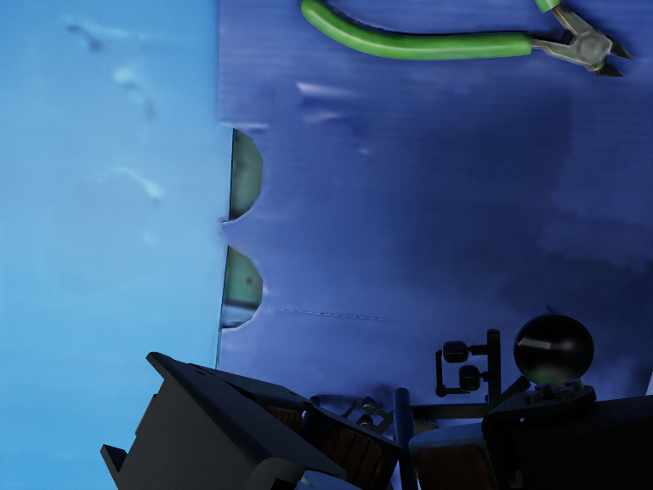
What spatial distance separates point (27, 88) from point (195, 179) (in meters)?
0.079

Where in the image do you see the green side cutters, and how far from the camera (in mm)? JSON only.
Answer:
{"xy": [586, 39], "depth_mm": 209}

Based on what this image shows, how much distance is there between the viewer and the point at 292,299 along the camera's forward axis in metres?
0.253

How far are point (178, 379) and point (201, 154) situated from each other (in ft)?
0.537

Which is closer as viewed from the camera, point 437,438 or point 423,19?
point 437,438

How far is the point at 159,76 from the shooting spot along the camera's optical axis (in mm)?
236

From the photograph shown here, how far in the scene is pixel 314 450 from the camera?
82mm

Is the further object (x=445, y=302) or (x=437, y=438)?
(x=445, y=302)

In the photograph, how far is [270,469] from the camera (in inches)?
2.61

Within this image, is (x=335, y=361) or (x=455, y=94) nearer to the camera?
(x=455, y=94)

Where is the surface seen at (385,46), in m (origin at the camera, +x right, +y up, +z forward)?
(0.022, 0.074, 0.214)

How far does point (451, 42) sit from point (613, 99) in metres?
0.067

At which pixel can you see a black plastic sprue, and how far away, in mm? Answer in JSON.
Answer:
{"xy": [537, 358], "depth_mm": 168}

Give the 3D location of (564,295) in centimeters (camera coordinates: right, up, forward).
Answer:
(10.0, -2.1, 24.2)

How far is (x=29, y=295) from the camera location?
267 millimetres

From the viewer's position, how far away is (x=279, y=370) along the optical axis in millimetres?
262

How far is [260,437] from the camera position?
73 millimetres

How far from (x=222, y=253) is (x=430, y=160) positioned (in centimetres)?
9.8

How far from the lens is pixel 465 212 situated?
23.6cm
